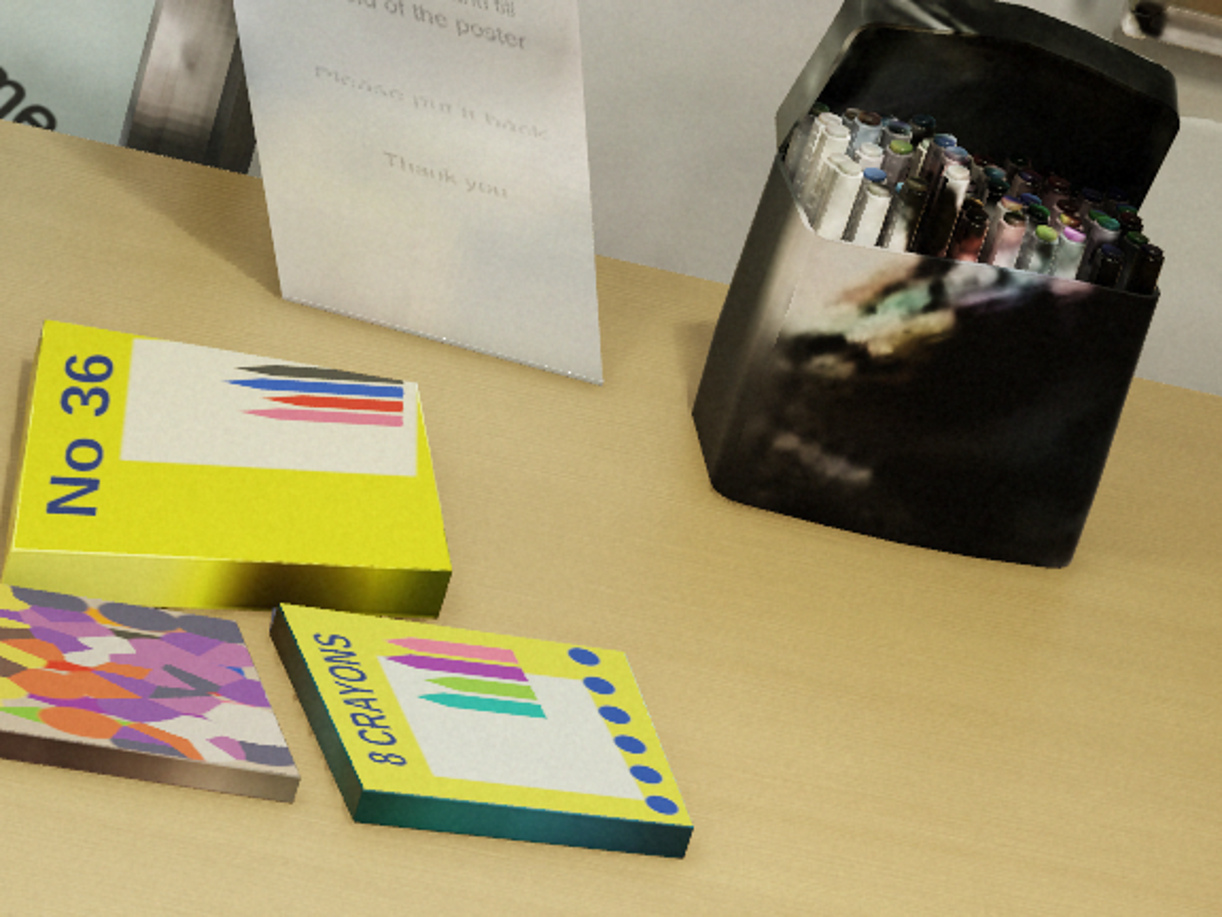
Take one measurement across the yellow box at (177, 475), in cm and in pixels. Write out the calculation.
Real span ≈ 19.7 cm
Endpoints: (19, 451), (442, 517)
Span in the image = sqrt((442 - 19)^2 + (517 - 451)^2) = 428 px
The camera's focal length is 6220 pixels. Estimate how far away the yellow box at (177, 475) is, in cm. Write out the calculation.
Depth = focal length * real span / span in the image = 6220 * 19.7 / 428 = 286.3 cm
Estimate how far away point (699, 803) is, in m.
2.71
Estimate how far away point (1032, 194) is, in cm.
299.7
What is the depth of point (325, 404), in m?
2.89
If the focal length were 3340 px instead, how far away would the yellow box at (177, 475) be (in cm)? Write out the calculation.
Depth = focal length * real span / span in the image = 3340 * 19.7 / 428 = 153.7 cm
